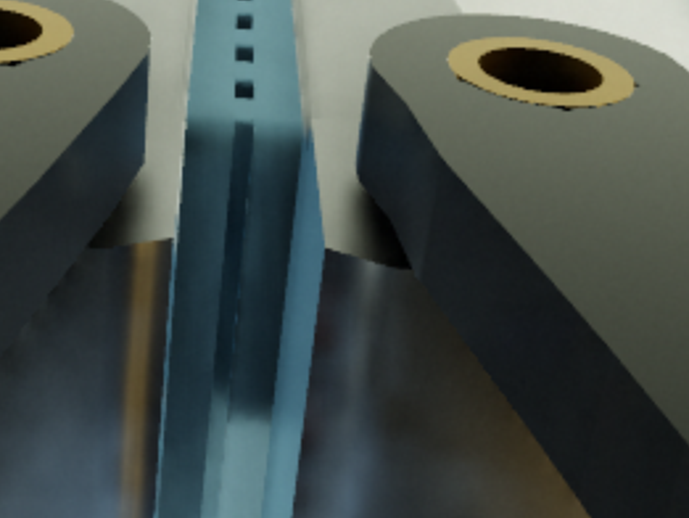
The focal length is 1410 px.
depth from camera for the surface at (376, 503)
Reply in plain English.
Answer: The surface at (376, 503) has a depth from the camera of 0.047 m.
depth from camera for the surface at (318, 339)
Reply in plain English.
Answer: The surface at (318, 339) has a depth from the camera of 0.045 m.
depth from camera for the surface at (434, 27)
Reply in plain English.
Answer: The surface at (434, 27) has a depth from the camera of 0.049 m.
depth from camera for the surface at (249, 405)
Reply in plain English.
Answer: The surface at (249, 405) has a depth from the camera of 0.062 m.
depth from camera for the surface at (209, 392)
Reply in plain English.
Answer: The surface at (209, 392) has a depth from the camera of 0.061 m.
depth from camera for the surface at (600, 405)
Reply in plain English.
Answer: The surface at (600, 405) has a depth from the camera of 0.032 m.
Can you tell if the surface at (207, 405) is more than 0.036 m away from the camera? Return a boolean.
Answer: True
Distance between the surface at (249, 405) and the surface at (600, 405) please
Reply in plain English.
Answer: The vector from the surface at (249, 405) to the surface at (600, 405) has a length of 0.032 m.
